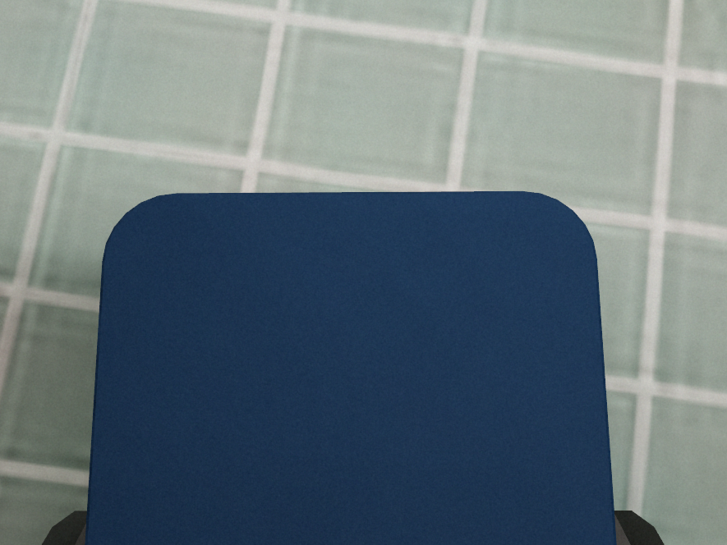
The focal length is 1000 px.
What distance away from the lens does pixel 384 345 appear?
12.2 cm

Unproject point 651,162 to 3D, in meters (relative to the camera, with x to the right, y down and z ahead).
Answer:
(0.068, -0.026, 0.239)

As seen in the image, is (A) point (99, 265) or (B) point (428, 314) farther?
(A) point (99, 265)

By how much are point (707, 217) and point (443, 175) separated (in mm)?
63

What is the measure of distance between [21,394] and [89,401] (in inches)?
0.61

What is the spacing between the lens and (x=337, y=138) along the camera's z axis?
0.24 m

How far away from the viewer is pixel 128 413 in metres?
0.12

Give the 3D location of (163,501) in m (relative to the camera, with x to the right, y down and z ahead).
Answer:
(-0.023, 0.027, 0.117)

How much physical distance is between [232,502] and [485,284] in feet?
0.13

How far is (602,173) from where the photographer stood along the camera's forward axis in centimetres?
23.8

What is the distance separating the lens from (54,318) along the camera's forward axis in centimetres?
22.9

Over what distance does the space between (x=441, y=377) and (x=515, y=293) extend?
1.4 cm

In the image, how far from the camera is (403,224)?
0.12 metres

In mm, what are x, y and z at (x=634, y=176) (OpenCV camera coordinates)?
(64, -23, 238)

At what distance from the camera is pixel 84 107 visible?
0.24 m

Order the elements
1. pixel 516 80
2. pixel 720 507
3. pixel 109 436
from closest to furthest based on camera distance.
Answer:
pixel 109 436 → pixel 720 507 → pixel 516 80

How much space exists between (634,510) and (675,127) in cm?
9.1

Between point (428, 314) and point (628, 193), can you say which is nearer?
point (428, 314)

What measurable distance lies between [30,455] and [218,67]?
0.10 m

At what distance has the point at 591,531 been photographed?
11.7cm

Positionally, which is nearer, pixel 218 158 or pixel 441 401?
pixel 441 401

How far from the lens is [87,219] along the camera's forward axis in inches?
9.24

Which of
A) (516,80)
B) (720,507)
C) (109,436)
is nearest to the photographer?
(109,436)
